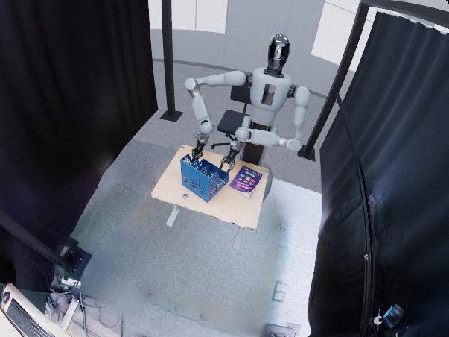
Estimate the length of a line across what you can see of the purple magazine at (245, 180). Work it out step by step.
Real size: about 18.3 cm
Edges: (236, 175), (256, 186)
Size in pixels = sqrt((256 - 236)^2 + (186 - 175)^2) = 23 px
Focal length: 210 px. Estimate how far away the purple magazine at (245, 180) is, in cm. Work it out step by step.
Distance from the camera = focal length * real size / size in pixels = 210 * 18.3 / 23 = 167.1 cm
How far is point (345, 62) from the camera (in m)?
1.591
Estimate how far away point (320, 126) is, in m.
2.321
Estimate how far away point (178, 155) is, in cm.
178.6
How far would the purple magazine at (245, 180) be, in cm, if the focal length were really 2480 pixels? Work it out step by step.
Distance from the camera = focal length * real size / size in pixels = 2480 * 18.3 / 23 = 1973.2 cm
